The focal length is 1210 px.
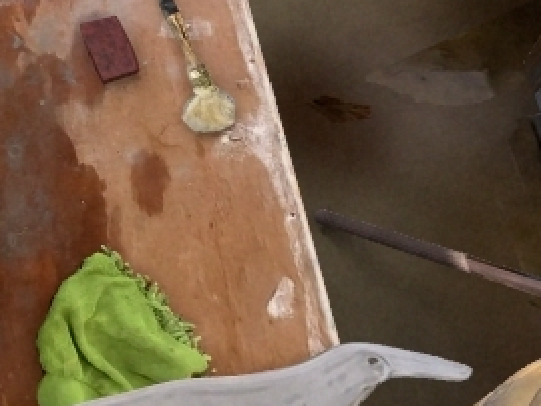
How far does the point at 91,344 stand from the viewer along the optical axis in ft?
3.466

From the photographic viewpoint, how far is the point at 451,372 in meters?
1.164

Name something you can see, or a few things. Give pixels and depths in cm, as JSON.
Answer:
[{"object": "long thin pole", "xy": [437, 254], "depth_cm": 180.1}, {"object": "paint brush", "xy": [214, 99], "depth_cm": 120.4}]

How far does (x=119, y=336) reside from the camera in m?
1.065

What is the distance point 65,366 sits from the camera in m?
1.042
